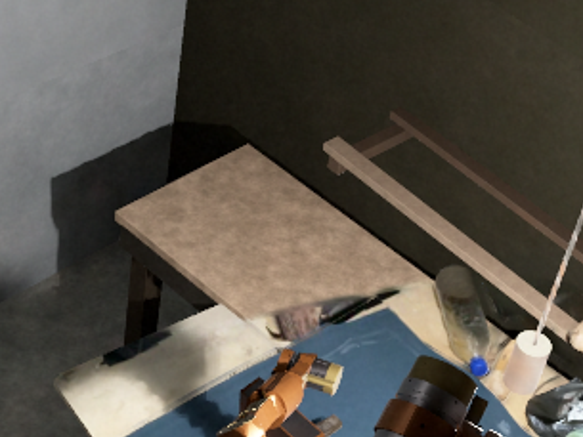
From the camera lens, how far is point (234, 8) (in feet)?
10.085

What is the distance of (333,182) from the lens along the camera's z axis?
3.077 metres

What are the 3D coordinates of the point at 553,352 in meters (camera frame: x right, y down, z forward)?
(0.535, 0.274, 2.804)

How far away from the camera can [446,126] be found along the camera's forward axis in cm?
275.9

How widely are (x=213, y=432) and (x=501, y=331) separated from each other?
2.376ft

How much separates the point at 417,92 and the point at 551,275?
17.87 inches

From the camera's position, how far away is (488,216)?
9.113 feet

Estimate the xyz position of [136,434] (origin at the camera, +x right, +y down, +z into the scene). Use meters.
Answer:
(-0.271, 0.380, 2.464)

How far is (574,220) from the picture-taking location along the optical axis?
2.617m

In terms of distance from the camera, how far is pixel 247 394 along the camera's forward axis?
2284 millimetres

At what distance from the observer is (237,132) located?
3.248 m

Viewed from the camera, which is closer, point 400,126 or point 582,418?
point 582,418

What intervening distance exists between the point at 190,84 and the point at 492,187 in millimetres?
919

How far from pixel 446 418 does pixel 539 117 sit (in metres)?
1.218

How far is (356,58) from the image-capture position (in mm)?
2862

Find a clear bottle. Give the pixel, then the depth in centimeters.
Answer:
[463,312], 267.9 centimeters

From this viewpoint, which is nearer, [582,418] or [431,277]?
[582,418]
